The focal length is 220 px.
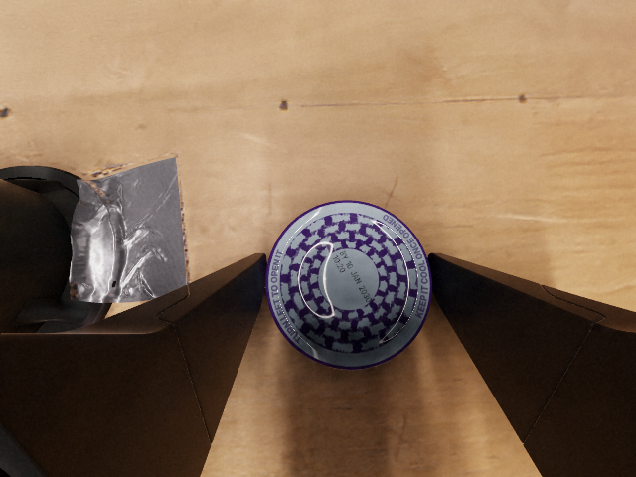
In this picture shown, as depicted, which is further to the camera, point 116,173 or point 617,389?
point 116,173

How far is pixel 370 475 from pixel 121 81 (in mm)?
231

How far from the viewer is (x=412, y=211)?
0.367 feet

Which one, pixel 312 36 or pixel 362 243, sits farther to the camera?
pixel 312 36

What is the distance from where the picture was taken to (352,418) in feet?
0.309

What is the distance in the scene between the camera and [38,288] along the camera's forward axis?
8.4 cm

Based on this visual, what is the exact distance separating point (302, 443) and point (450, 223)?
4.74 inches

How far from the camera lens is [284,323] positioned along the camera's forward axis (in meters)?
0.083

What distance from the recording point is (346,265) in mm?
87

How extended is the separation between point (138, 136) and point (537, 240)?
213mm

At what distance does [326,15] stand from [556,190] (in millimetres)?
164

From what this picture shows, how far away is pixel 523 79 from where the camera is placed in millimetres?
127

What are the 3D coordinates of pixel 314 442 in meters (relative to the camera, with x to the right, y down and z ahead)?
(-0.001, 0.086, 0.092)

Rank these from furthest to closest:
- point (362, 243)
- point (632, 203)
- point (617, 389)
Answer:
point (632, 203) → point (362, 243) → point (617, 389)

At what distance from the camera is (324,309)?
0.279 ft

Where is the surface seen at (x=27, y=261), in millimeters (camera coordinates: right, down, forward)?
(-106, 9, 81)

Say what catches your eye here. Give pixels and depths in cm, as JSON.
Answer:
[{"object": "silver duct tape strip", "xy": [118, 223], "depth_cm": 10.7}]

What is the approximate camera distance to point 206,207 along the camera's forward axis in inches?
4.39
